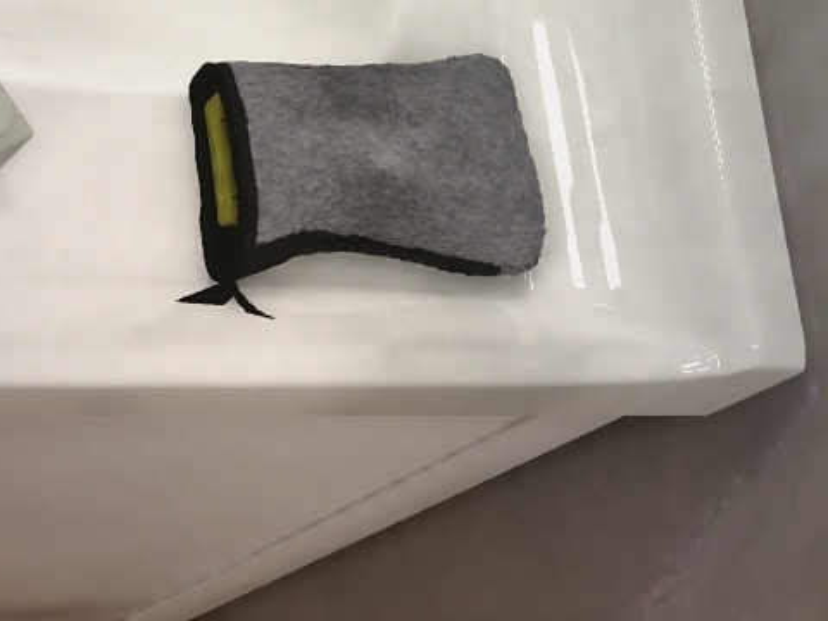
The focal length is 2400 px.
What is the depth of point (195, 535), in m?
1.276
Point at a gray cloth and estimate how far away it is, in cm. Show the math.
Pixel: (376, 178)
Endpoints: (200, 191), (539, 181)
Span in pixels = sqrt((539 - 200)^2 + (191 - 181)^2) = 339 px
Physical span: about 14.8 cm
Distance from the camera = focal length * physical span / span in pixels = 2400 * 14.8 / 339 = 104.8 cm
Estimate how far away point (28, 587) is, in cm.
137.3
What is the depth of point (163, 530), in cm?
125.2
